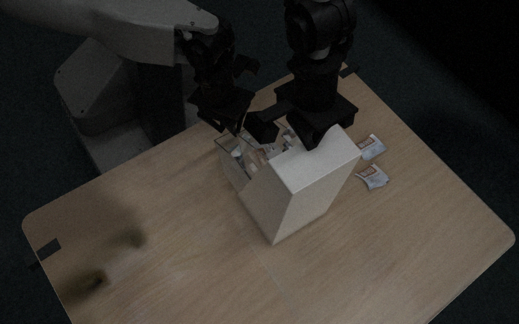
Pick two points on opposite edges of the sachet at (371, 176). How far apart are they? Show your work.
Physical span ≈ 5.1 cm
Opposite edges: (364, 168), (381, 186)
Span in the image = √((381 - 364)² + (186 - 168)²) = 25 px
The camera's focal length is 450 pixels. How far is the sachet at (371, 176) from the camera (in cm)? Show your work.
Depth = focal length · physical span / span in the image = 450 · 5.1 / 25 = 91.8 cm
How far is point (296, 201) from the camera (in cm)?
68.9
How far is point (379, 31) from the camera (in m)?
2.192
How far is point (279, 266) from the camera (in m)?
0.846
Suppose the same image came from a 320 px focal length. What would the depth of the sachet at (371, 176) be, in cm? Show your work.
Depth = focal length · physical span / span in the image = 320 · 5.1 / 25 = 65.3 cm
